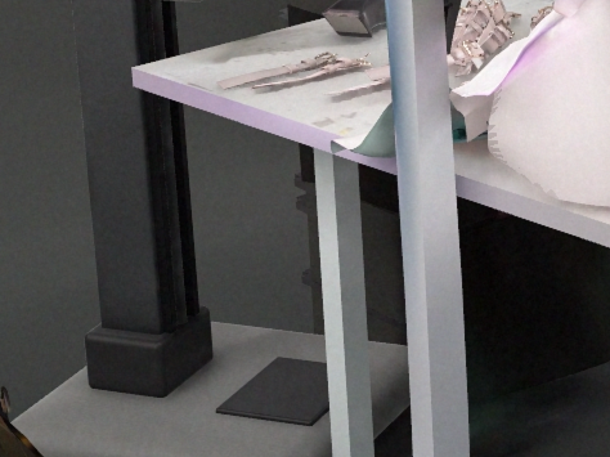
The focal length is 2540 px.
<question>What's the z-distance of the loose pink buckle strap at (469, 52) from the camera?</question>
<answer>Roughly 10.0 feet</answer>
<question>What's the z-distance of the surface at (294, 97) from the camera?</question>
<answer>Roughly 10.1 feet</answer>
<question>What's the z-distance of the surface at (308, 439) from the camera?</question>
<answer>Roughly 11.3 feet</answer>
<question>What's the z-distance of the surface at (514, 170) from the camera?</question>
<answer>Roughly 8.8 feet</answer>
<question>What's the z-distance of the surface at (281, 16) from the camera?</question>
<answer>Roughly 13.5 feet</answer>
